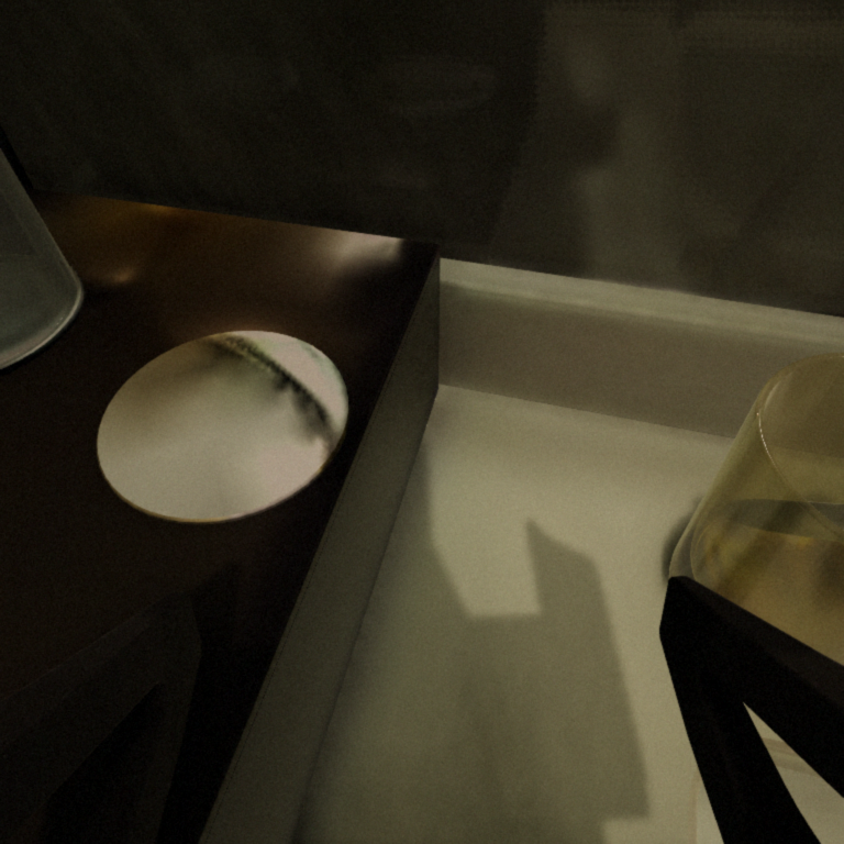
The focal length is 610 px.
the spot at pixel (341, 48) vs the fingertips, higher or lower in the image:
higher
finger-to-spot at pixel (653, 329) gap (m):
0.169
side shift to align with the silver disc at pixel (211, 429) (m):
0.059 to the left
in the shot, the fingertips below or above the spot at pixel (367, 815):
above
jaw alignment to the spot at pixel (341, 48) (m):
0.027 to the left and 0.098 up
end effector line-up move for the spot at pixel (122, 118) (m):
0.119 to the left and 0.077 up
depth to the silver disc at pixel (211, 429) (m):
0.168
